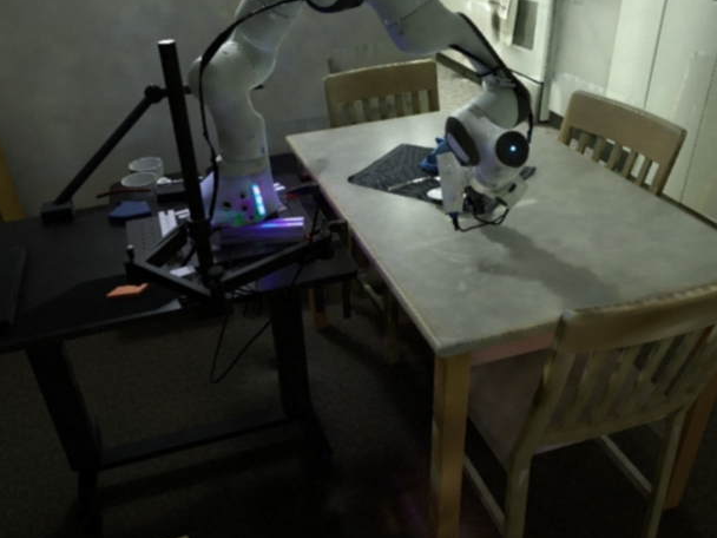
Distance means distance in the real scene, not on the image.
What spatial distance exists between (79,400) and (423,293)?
3.238ft

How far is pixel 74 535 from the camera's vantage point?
172.3cm

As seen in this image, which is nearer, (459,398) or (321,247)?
(321,247)

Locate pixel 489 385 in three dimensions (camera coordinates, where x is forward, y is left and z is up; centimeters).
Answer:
(153.3, -30.4, -27.0)

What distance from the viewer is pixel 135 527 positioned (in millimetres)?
1740

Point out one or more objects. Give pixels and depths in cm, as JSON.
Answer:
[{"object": "wooden chair", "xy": [525, 424], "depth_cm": 126.1}, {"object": "dark gray placemat", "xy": [387, 168], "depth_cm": 187.2}]

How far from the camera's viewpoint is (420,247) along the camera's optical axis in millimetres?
1486

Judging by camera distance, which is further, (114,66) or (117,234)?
(114,66)

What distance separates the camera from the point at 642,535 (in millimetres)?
1627

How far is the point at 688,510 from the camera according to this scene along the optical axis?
1.762 meters

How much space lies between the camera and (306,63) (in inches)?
113.60

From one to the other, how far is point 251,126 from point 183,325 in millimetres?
1292

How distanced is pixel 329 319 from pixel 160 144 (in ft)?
3.658

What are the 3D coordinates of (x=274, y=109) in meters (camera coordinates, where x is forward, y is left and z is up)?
(2.942, 0.382, 0.721)

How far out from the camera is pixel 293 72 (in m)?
2.888

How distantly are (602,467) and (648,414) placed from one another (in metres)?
0.636

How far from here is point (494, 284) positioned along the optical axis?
4.409ft

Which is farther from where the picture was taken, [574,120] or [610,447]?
[574,120]
